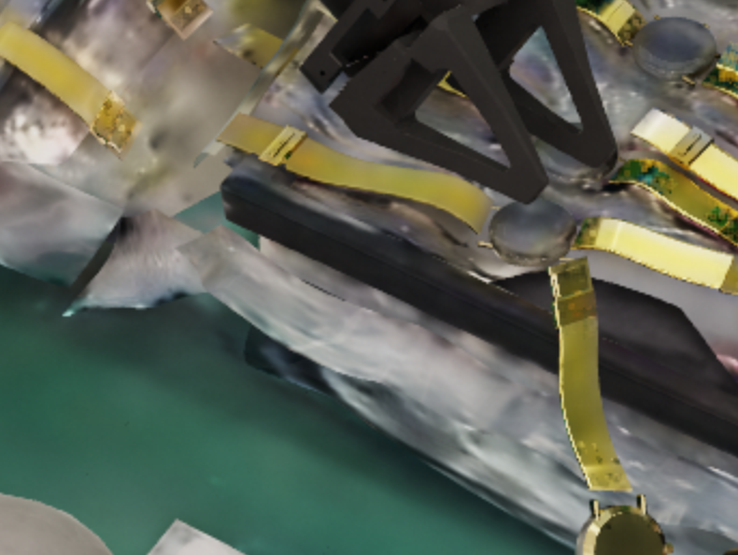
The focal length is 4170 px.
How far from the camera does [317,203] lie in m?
1.850

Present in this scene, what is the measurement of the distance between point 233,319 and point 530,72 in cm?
19.3

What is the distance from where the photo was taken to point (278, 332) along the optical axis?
1862 millimetres

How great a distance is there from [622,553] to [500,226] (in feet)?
0.884

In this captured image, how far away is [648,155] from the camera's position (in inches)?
73.80

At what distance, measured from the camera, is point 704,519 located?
5.827 feet

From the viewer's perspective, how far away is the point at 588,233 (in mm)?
1838

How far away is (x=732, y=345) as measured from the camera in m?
1.796

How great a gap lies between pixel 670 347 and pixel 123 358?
293 mm

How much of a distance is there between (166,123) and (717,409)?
0.360 m

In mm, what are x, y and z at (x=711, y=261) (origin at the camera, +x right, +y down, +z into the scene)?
(150, -7, 1823)

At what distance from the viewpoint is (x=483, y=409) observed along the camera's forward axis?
1835 millimetres

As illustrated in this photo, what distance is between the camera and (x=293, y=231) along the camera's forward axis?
72.94 inches

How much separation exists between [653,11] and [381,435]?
234 millimetres

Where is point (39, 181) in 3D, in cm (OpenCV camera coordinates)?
(-15.4, -4.5, 194.7)

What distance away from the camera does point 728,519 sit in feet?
5.814

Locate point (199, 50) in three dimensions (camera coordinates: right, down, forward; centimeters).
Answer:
(-8.2, -11.0, 201.8)
